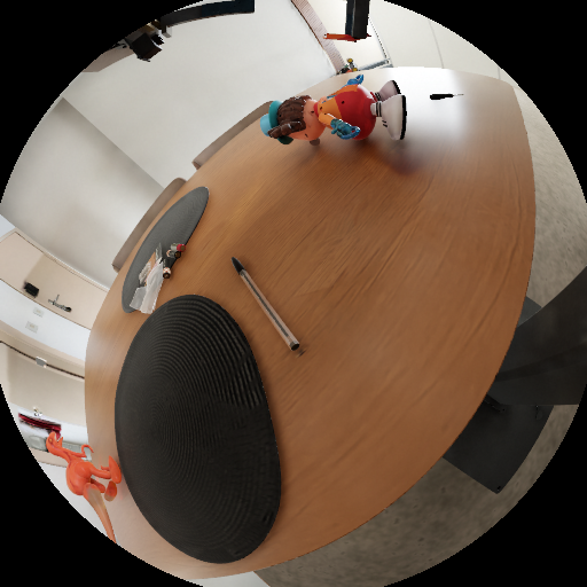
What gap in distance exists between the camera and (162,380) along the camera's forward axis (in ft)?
0.752

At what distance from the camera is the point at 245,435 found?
0.485 feet

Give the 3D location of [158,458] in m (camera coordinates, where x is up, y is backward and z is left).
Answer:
(-0.215, -0.176, 0.176)

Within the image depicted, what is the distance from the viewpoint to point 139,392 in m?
0.247

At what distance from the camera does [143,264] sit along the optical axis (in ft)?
1.518

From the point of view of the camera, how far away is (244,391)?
0.167 meters

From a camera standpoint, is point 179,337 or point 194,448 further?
point 179,337

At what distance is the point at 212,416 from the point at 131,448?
238 millimetres

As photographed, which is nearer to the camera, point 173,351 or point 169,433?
point 169,433

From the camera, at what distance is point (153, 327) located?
29.4 centimetres

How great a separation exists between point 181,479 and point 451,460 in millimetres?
644

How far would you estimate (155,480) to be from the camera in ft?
0.530

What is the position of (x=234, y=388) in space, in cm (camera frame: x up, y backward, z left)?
(-8.6, -17.4, 5.4)

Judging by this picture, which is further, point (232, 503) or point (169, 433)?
point (169, 433)

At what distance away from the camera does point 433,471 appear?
49.6cm

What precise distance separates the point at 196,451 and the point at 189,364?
0.329 ft

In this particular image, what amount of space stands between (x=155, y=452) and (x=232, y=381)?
0.603 ft

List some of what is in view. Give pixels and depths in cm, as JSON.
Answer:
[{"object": "clear pen", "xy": [292, 343], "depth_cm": 16.2}, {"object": "black round placemat", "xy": [188, 431], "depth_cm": 17.5}, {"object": "clear plastic bag", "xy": [142, 296], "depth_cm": 35.3}]
